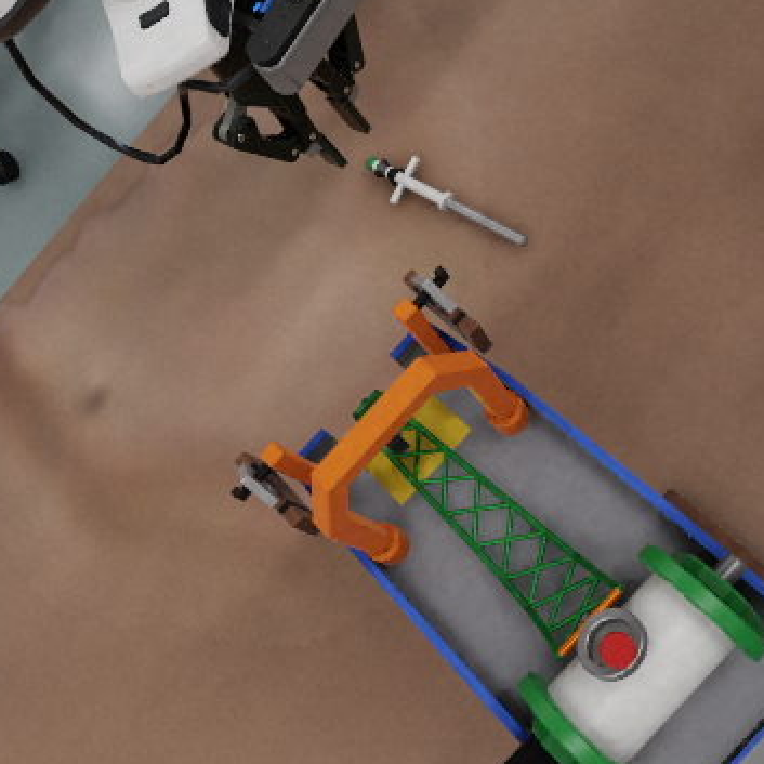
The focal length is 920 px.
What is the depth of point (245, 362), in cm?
73.7
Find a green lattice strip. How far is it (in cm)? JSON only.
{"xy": [620, 615], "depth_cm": 34.1}
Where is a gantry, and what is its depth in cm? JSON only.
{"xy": [375, 542], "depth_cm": 40.7}
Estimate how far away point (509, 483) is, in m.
0.428
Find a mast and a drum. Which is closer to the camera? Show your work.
Mast: pixel (379, 169), depth ≈ 73.1 cm
Drum: pixel (565, 706), depth ≈ 33.9 cm
Comparison: 33.9 < 73.1
Answer: drum
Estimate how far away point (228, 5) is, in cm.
51.8
